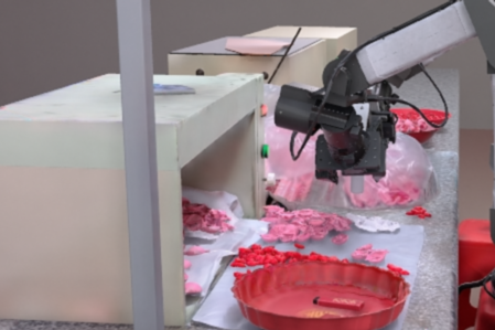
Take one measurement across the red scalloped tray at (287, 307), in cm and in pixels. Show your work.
True size ≈ 24.3 cm
Edges: (237, 299), (405, 299)
Size in pixels = 405 − 237 = 168 px
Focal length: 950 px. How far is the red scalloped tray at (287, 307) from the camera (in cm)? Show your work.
Depth = focal length × true size ÷ size in pixels = 950 × 24.3 ÷ 168 = 137.4 cm
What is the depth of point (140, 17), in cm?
107.9
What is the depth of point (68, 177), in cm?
128.5
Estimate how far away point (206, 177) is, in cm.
185.5
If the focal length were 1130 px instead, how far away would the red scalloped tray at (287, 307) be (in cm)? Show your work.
Depth = focal length × true size ÷ size in pixels = 1130 × 24.3 ÷ 168 = 163.4 cm
